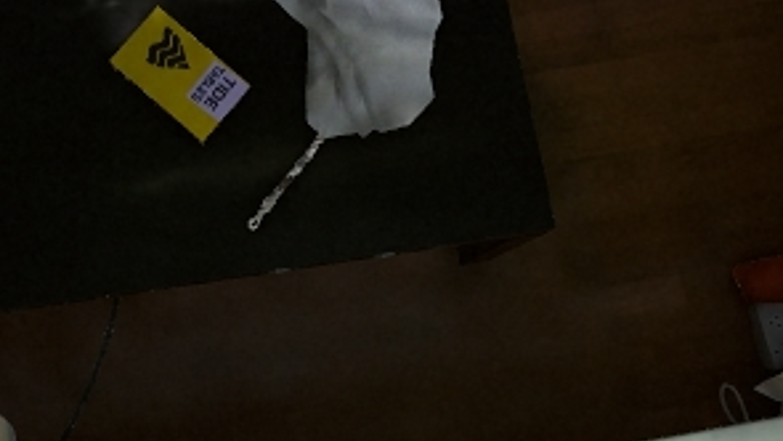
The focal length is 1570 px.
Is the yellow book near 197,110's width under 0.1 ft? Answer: Nope.
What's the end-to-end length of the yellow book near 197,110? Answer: Approximately 0.6 ft.
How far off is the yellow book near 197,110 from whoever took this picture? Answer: Approximately 7.2 ft.
